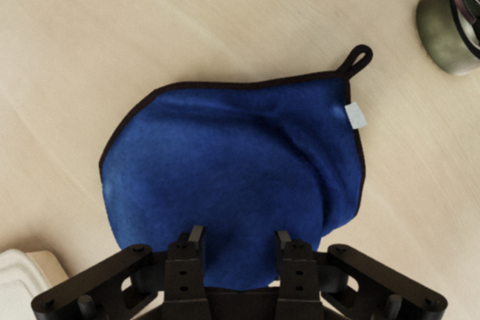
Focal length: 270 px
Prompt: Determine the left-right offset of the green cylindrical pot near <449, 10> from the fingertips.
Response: 18.8 cm right.

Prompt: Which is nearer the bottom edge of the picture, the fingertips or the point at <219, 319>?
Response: The point at <219, 319>.

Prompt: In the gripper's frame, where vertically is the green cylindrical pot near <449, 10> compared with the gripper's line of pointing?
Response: 17.2 cm up.

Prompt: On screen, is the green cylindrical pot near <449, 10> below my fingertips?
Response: No.

